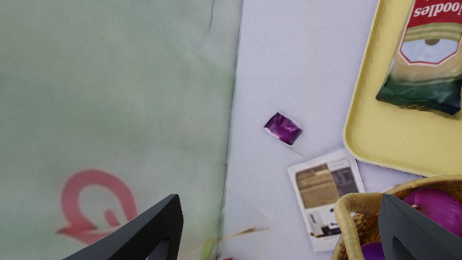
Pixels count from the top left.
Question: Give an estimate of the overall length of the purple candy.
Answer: 2.2 inches

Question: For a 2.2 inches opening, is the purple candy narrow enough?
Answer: yes

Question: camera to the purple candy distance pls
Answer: 19.9 inches

